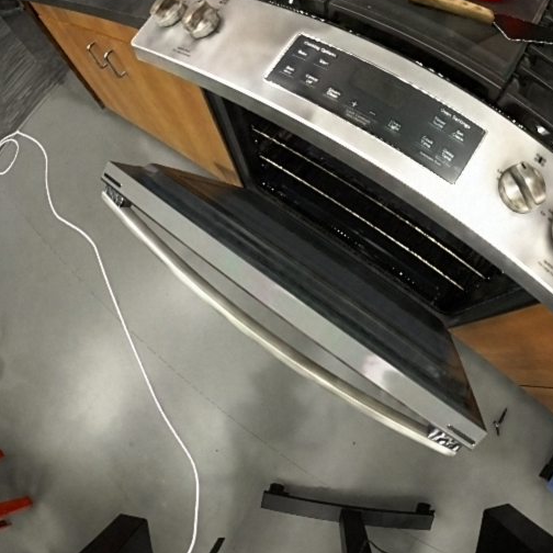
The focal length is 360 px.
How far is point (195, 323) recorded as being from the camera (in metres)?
1.267

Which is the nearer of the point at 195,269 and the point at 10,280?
the point at 195,269

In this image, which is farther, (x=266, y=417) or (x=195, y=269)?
(x=195, y=269)

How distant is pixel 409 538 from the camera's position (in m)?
0.996

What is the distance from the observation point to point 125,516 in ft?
0.226

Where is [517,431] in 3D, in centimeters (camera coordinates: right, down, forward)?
(88.2, 57.4, 103.8)

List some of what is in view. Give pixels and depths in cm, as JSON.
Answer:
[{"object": "stove grate", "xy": [517, 108], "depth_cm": 29.9}, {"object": "oven door", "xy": [262, 247], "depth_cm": 53.2}, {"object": "stove knob", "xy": [523, 190], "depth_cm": 28.4}, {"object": "utensil", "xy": [515, 33], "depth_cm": 31.8}]

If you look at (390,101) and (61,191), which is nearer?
(390,101)

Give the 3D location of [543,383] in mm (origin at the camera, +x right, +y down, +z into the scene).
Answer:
(767, 309, 810)

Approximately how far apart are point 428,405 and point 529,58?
482mm

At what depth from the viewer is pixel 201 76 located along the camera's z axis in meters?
0.414

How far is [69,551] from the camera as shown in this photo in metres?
1.092

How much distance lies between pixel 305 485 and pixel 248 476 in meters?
0.200

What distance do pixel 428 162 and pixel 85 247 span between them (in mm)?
1441

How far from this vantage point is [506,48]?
316 mm

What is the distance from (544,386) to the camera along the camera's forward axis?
0.829 meters

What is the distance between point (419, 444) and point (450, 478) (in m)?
0.189

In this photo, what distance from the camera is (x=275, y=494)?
1.019 metres
